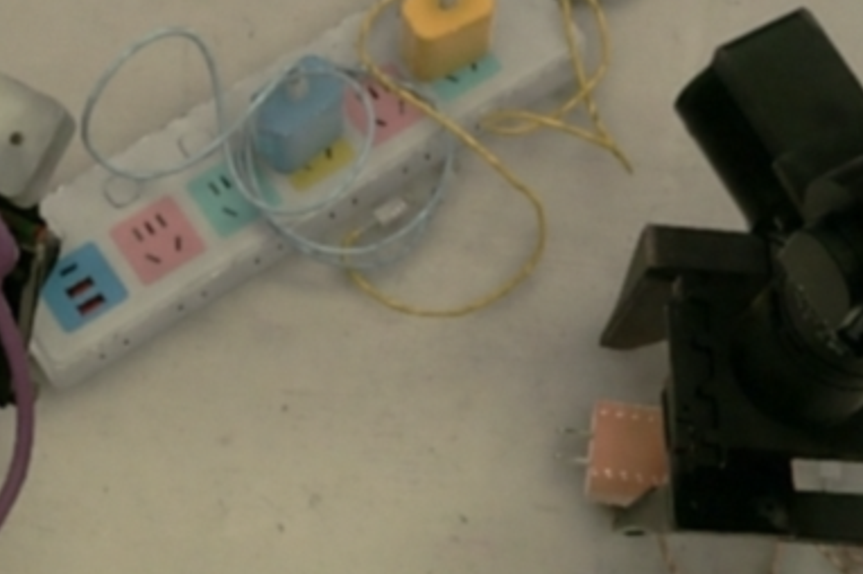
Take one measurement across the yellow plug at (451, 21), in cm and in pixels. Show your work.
True size ≈ 5.3 cm
Endpoints: (399, 47), (495, 0)
Apparent size = √((495 − 399)² + (47 − 0)²) = 107 px
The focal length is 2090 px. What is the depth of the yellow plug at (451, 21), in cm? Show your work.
Distance = focal length × true size ÷ apparent size = 2090 × 5.3 ÷ 107 = 103.5 cm
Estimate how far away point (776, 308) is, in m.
0.78
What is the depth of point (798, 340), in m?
0.77
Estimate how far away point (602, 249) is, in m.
0.99
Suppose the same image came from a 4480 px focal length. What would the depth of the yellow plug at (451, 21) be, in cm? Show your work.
Distance = focal length × true size ÷ apparent size = 4480 × 5.3 ÷ 107 = 221.9 cm
